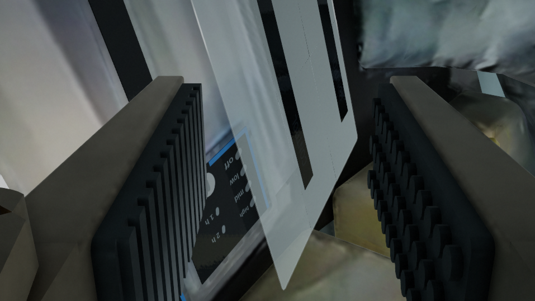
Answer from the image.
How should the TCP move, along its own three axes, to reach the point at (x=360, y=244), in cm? 3.6 centimetres right; 10.9 centimetres down; 16.8 centimetres forward
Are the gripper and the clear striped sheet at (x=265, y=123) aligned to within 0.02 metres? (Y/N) N
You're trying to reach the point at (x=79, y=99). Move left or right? Left
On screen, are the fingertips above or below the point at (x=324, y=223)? Above
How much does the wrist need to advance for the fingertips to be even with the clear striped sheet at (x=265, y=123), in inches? 4.5 inches
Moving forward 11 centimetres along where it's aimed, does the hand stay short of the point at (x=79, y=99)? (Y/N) N
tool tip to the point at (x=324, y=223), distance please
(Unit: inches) 7.9 inches
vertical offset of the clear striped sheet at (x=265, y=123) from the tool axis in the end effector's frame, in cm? 3.3 centimetres down
